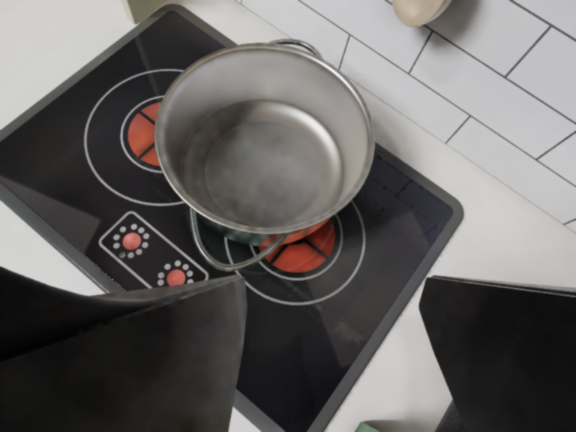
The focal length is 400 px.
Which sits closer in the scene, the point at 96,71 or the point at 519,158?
the point at 519,158

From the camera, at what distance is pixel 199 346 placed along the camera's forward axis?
5.6cm

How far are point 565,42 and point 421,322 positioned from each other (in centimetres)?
16.7

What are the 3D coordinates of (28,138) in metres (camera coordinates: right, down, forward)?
(-0.171, -0.051, 0.262)

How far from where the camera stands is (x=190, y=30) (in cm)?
30.4

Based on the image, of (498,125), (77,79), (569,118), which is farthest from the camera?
(77,79)

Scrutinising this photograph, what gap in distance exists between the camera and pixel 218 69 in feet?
0.797

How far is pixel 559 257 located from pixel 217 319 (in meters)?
0.282

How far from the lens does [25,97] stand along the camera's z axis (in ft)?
0.908

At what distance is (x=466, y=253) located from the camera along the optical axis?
0.869ft

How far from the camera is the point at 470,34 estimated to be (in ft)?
0.721

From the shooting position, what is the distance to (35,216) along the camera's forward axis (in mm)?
245

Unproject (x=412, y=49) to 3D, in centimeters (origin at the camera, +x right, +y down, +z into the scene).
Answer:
(7.8, -10.5, 25.1)

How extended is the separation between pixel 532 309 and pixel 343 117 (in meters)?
0.209

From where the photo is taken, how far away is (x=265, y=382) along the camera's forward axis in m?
0.223

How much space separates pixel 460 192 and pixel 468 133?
41 millimetres

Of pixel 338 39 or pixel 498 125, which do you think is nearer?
pixel 498 125
